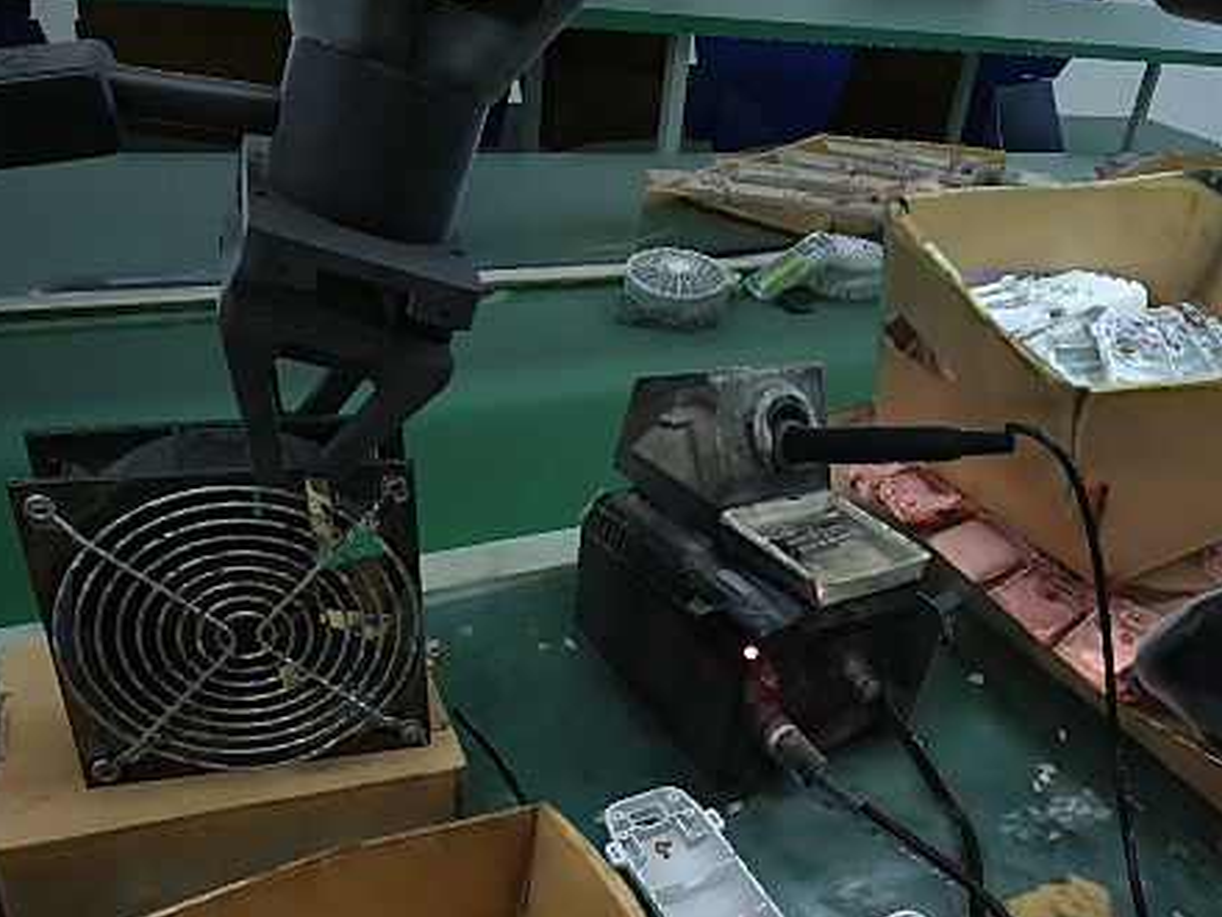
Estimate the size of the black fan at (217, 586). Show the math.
True size ≈ 12.9 cm
Edge pixels: (205, 419), (232, 769)
Apparent size = √((232 - 205)² + (769 - 419)²) = 351 px
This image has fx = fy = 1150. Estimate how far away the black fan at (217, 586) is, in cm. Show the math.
Depth = focal length × true size / apparent size = 1150 × 12.9 / 351 = 42.3 cm
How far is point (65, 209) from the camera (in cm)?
101.2
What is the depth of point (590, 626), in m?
0.597
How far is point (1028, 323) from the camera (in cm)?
71.0
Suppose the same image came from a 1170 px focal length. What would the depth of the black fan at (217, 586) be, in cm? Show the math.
Depth = focal length × true size / apparent size = 1170 × 12.9 / 351 = 43.0 cm
